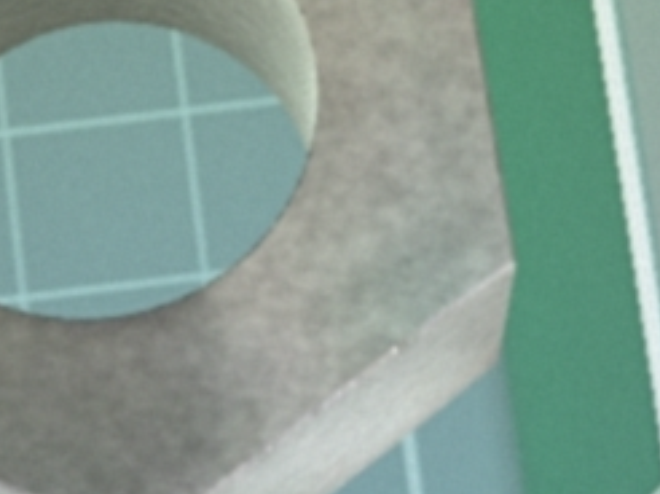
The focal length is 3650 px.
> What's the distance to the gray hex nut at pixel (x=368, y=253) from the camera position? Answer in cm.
~38.9 cm
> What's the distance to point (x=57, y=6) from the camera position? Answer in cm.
~44.0 cm
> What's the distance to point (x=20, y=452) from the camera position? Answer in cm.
~38.3 cm
